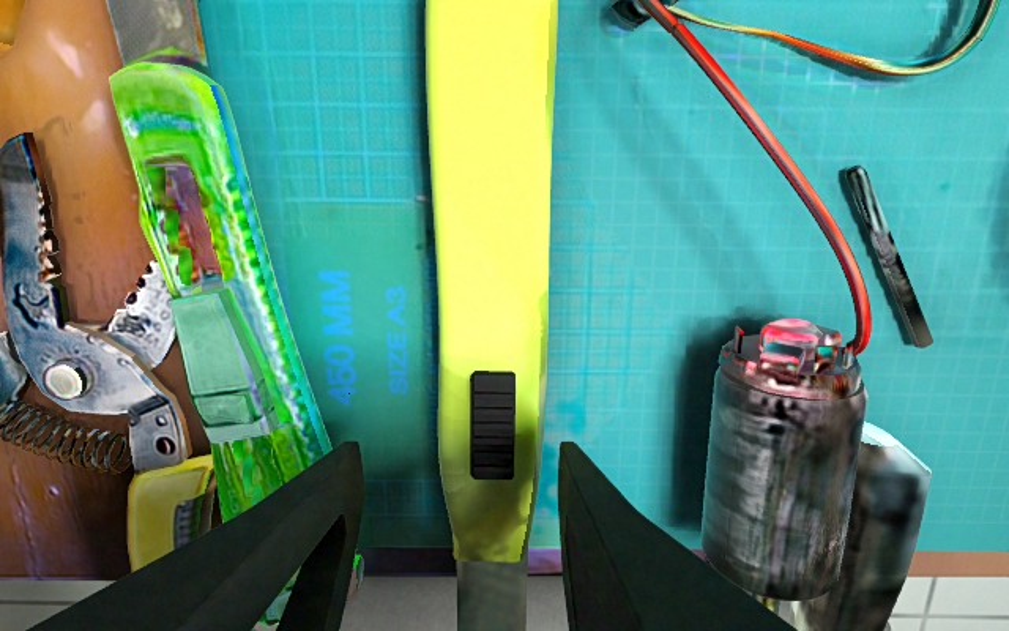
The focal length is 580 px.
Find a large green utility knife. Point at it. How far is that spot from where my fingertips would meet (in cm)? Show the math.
Where the fingertips would meet: pixel (460, 464), depth ≈ 12.1 cm
Large green utility knife: pixel (199, 171), depth ≈ 11.4 cm
Forward = object depth - fingertip depth = 11.4 - 12.1 = -0.7 cm
Right of the fingertips ≈ -5.1 cm
Down from the fingertips ≈ -6.0 cm
Total distance = √(forward² + right² + down²) = √((-0.7)² + (-5.1)² + (-6.0)²) = 7.9 cm
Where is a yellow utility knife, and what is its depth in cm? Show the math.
Location: (508, 259)
Opposite edges: (438, 315), (548, 315)
Span in pixels = 548 - 438 = 110 px
Actual span ≈ 2.4 cm
Distance from the camera = focal length × actual span / span in pixels = 580 × 2.4 / 110 = 12.7 cm
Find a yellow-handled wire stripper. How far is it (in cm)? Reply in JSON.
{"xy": [95, 365], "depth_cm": 13.2}
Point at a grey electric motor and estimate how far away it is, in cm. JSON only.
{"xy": [814, 500], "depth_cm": 11.4}
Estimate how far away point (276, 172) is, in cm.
12.8
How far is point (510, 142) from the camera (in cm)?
11.4
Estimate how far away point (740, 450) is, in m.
0.119
